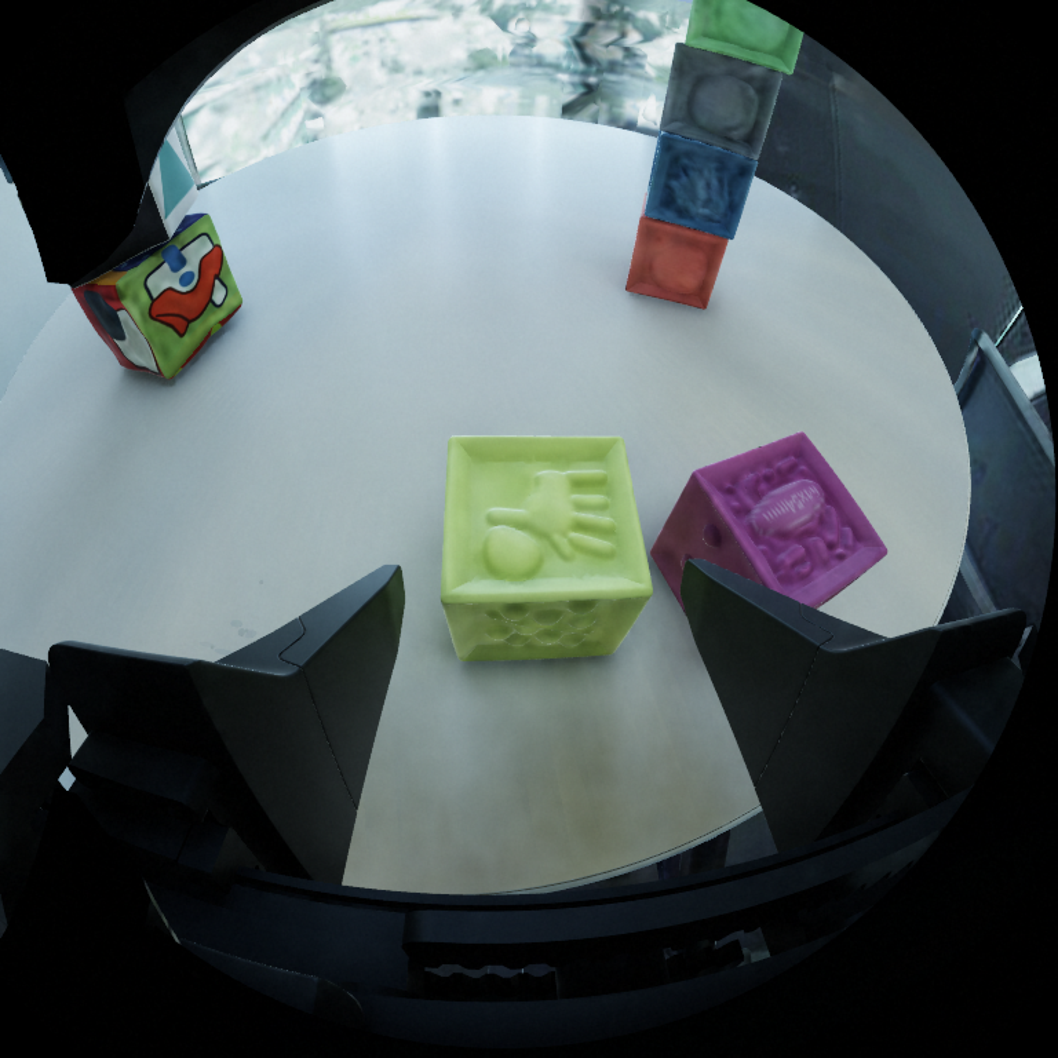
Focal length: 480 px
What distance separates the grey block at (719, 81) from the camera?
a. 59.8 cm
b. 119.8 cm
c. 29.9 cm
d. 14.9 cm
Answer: d
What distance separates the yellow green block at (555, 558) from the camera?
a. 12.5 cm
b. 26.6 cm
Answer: a
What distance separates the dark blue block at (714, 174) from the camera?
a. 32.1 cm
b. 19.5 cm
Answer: b
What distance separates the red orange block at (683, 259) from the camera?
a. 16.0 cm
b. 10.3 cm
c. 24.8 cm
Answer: c
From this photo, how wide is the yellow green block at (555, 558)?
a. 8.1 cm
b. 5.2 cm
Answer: b
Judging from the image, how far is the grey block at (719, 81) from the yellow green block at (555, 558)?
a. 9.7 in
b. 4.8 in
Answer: a
